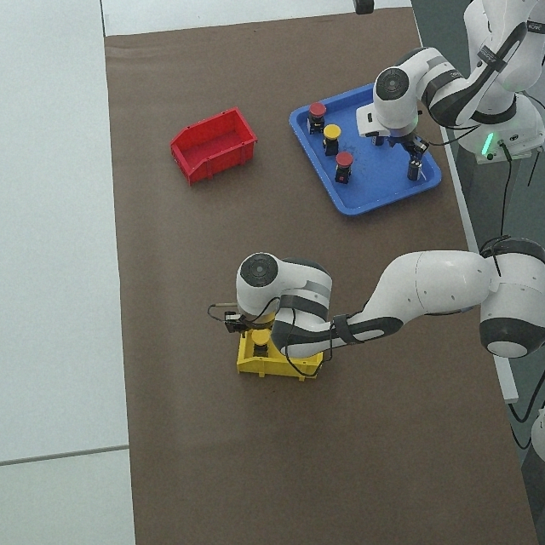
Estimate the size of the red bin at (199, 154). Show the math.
Real span ≈ 19.8 cm
Edge pixels: (176, 162), (251, 130)
Span in the image = sqrt((251 - 176)^2 + (162 - 130)^2) = 82 px
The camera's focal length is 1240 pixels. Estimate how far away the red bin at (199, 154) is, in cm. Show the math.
Distance from the camera = focal length * real span / span in the image = 1240 * 19.8 / 82 = 299.4 cm
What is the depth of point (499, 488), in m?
2.522
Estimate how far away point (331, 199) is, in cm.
289.5
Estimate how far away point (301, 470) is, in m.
2.551
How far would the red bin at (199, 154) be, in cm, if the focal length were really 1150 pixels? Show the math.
Distance from the camera = focal length * real span / span in the image = 1150 * 19.8 / 82 = 277.7 cm
